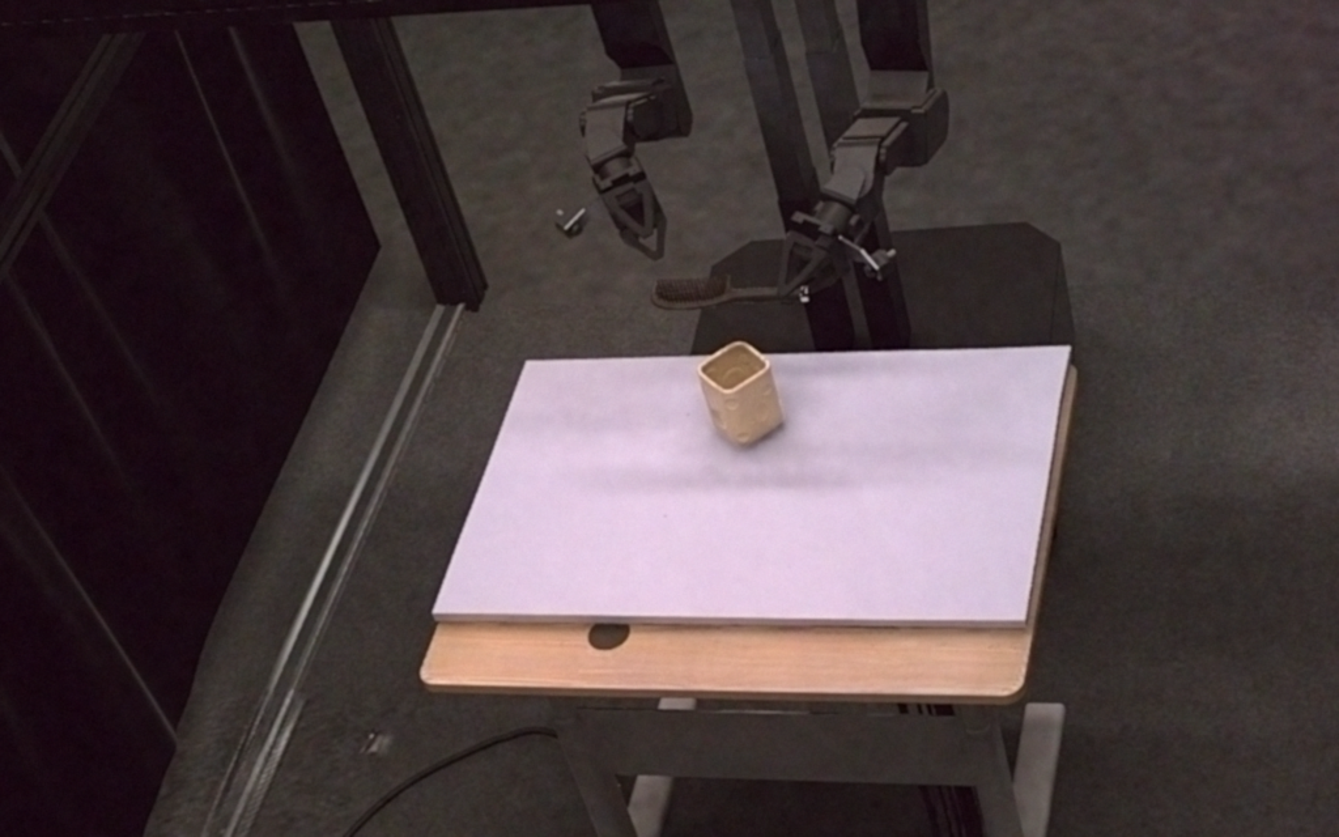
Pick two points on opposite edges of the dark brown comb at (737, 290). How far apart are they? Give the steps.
Actual size ≈ 21.4 cm
Endpoints: (650, 296), (807, 287)
Size in pixels = √((807 − 650)² + (296 − 287)²) = 157 px
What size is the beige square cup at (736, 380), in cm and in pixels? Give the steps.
Actual size ≈ 13.4 cm
Endpoints: (727, 346), (754, 440)
Size in pixels = √((754 − 727)² + (440 − 346)²) = 98 px
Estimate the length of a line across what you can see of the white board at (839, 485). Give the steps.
Actual size ≈ 79.6 cm
Endpoints: (482, 480), (1049, 488)
Size in pixels = √((1049 − 482)² + (488 − 480)²) = 567 px
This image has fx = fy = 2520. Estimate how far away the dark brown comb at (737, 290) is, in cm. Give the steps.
Distance from the camera = focal length × actual size ÷ size in pixels = 2520 × 21.4 ÷ 157 = 343.5 cm
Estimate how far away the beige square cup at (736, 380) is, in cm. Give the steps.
Distance from the camera = focal length × actual size ÷ size in pixels = 2520 × 13.4 ÷ 98 = 344.6 cm
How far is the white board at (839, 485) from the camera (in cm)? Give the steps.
Distance from the camera = focal length × actual size ÷ size in pixels = 2520 × 79.6 ÷ 567 = 353.8 cm
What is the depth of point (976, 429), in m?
3.376
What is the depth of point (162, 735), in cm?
403.2
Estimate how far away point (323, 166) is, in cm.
472.1
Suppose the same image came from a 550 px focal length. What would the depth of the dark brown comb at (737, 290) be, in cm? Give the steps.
Distance from the camera = focal length × actual size ÷ size in pixels = 550 × 21.4 ÷ 157 = 75.0 cm
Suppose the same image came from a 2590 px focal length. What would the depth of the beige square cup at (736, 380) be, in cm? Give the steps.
Distance from the camera = focal length × actual size ÷ size in pixels = 2590 × 13.4 ÷ 98 = 354.1 cm
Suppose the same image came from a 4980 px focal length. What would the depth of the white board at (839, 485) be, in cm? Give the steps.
Distance from the camera = focal length × actual size ÷ size in pixels = 4980 × 79.6 ÷ 567 = 699.1 cm
